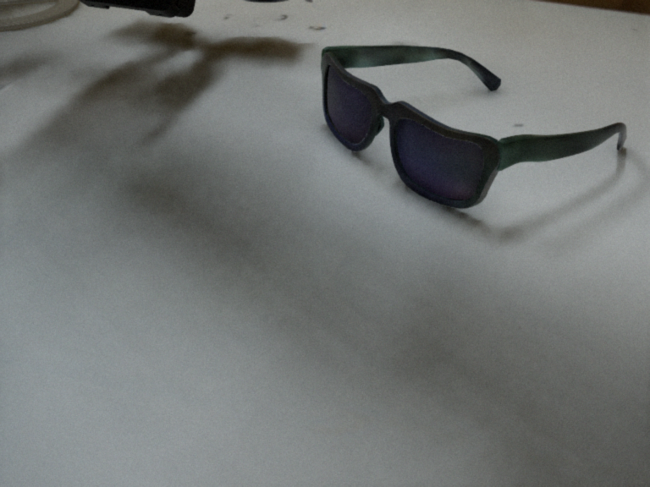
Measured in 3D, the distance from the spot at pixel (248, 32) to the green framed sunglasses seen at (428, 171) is 0.271m.
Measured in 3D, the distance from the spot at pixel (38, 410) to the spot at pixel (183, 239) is 0.114m.
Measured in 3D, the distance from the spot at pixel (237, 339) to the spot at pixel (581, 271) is 0.157m.
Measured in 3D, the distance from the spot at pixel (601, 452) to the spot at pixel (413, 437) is 0.062m.
